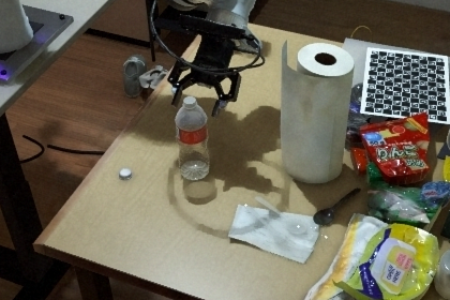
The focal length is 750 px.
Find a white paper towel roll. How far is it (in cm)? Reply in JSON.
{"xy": [306, 93], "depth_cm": 143.9}
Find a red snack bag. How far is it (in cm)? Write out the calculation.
Pixel: (393, 143)
Opposite edges: (370, 158), (428, 145)
Size in the image = sqrt((428 - 370)^2 + (158 - 145)^2) = 59 px
Real size: about 13.3 cm
Distance = focal length * real size / size in the image = 750 * 13.3 / 59 = 169.1 cm
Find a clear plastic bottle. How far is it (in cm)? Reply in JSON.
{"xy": [194, 162], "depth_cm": 157.2}
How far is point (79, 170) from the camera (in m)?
2.760
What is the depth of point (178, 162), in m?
1.660
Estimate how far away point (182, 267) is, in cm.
144.8
